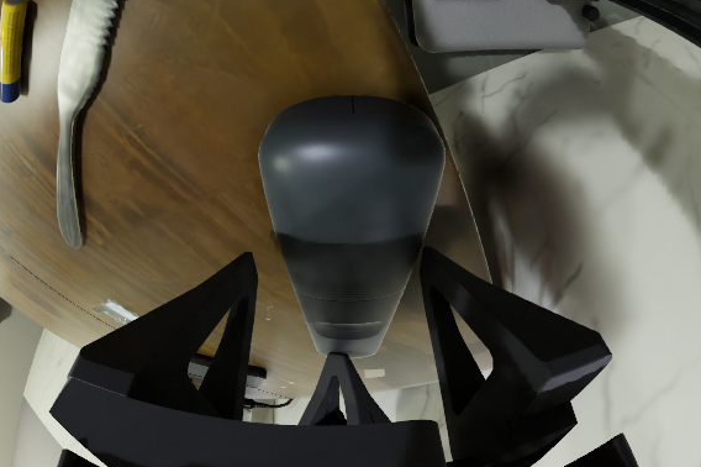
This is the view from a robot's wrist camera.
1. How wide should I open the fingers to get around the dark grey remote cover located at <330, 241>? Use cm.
4.9 cm
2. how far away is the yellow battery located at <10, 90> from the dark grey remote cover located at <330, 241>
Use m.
0.138 m
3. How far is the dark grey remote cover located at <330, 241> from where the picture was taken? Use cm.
9.2 cm
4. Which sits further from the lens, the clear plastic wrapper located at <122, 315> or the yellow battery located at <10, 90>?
The clear plastic wrapper
